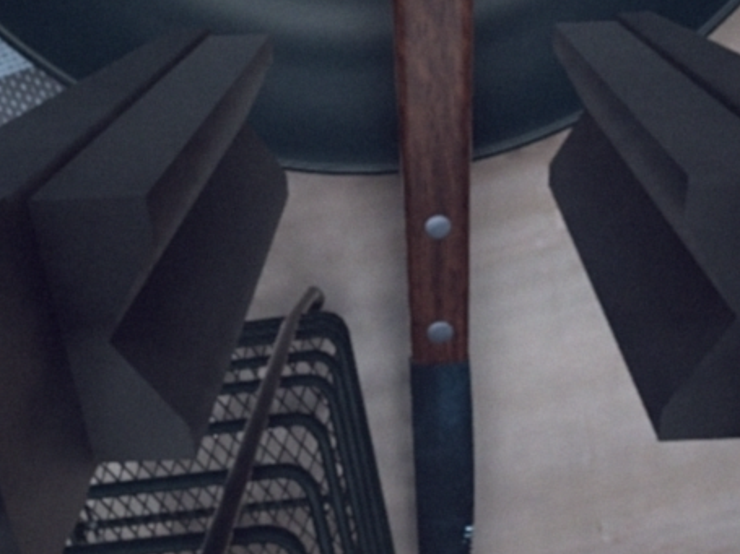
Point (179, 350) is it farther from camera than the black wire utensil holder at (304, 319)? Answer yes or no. No.
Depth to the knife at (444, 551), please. 23.6 cm.
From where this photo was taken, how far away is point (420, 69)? 15.7 cm.
